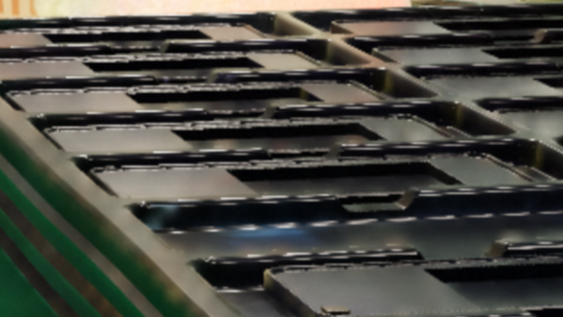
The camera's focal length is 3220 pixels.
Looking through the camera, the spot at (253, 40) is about 104.7 centimeters away.
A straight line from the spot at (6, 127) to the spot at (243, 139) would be 6.8 centimeters long.
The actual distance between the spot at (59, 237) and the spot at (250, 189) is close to 4.9 centimeters.
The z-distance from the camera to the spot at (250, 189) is 80.0 centimeters.
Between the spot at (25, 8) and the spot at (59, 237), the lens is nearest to the spot at (59, 237).
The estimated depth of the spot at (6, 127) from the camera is 87.3 centimeters.
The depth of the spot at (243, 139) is 89.6 centimeters.
